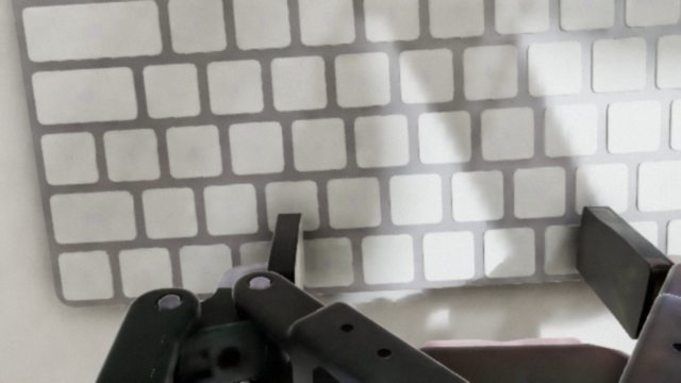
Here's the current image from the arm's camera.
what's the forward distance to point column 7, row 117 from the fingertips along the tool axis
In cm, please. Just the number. 0.7
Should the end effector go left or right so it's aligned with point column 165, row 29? left
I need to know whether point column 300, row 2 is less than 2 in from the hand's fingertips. no
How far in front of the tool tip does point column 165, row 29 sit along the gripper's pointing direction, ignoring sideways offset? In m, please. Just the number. 0.005
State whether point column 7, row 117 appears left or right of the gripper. left
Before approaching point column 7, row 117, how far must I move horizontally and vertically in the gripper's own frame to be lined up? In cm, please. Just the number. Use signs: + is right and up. (-13.5, 3.4)
